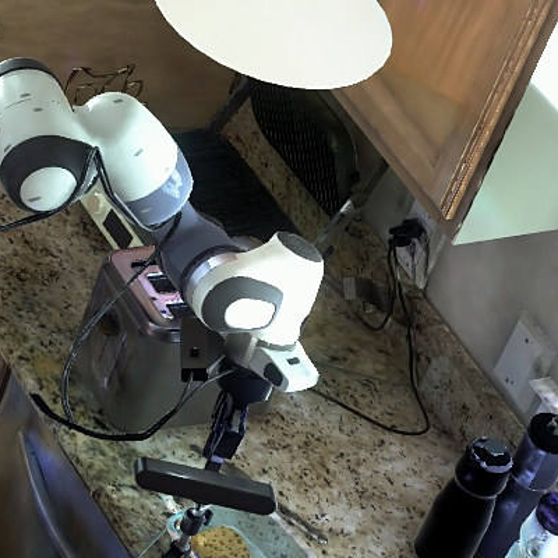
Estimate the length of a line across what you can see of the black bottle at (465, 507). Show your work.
Real size ≈ 8.2 cm
Endpoints: (436, 493), (490, 520)
Size in pixels = √((490 - 436)² + (520 - 493)²) = 60 px
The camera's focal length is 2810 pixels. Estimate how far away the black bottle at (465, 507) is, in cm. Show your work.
Distance = focal length × real size / size in pixels = 2810 × 8.2 / 60 = 384.0 cm
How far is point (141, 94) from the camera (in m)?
4.443
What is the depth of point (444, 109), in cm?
364.9
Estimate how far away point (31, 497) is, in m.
4.031
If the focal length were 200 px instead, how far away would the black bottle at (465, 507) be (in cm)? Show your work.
Distance = focal length × real size / size in pixels = 200 × 8.2 / 60 = 27.3 cm
